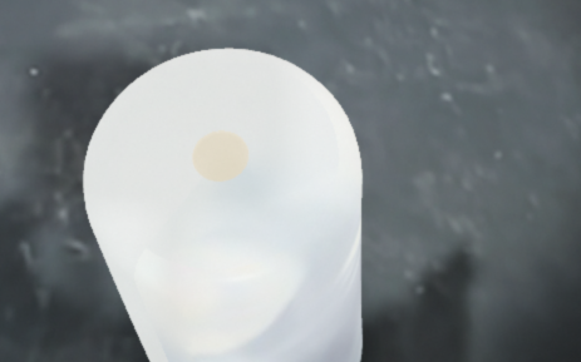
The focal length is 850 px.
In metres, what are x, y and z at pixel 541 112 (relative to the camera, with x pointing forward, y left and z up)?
(0.272, -0.081, 0.022)

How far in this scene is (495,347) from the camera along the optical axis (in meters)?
0.24

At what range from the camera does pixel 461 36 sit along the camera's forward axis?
284 millimetres

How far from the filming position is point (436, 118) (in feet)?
0.89

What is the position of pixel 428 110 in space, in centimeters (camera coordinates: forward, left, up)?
(27.2, -4.4, 2.3)

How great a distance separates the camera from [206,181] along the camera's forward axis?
0.17 meters

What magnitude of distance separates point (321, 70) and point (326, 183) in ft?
0.37

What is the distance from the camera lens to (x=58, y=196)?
258 millimetres

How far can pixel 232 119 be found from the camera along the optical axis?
0.18 metres

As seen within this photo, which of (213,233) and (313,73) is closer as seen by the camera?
(213,233)

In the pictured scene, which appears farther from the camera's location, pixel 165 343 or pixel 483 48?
pixel 483 48

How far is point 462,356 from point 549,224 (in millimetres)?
50

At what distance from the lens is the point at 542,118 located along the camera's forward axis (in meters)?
0.27

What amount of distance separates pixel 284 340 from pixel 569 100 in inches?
5.63

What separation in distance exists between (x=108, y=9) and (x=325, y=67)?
0.254ft

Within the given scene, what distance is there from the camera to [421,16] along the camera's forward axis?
288 mm

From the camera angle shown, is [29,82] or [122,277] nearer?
[122,277]
